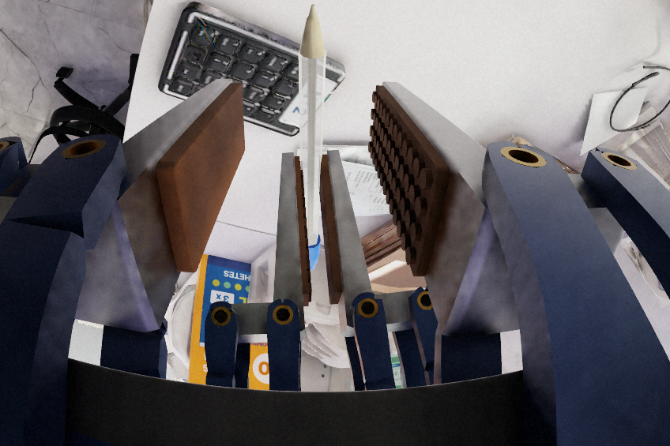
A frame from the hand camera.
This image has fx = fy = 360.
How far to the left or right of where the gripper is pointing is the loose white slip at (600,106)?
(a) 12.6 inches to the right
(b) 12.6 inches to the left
(a) 12.6 inches to the right
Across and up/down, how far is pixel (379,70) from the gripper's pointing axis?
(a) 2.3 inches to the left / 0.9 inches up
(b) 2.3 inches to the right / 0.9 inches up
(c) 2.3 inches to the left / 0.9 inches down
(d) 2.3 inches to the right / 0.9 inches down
(d) 2.3 inches to the right / 0.9 inches down
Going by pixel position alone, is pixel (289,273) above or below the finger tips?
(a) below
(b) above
(a) below
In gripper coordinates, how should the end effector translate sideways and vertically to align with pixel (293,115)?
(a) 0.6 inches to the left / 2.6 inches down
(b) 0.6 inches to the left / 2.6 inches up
(a) 0.6 inches to the left / 2.6 inches down
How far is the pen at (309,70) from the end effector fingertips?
0.5 inches
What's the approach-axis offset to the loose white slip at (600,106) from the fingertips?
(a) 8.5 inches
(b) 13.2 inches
(a) 8.5 inches
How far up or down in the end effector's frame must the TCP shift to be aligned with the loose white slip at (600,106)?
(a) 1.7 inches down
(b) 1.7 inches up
(a) 1.7 inches down
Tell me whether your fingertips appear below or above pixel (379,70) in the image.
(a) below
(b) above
(a) below
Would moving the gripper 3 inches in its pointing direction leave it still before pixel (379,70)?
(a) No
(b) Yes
(b) Yes
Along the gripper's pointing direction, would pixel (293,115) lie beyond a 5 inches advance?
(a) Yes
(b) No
(a) Yes
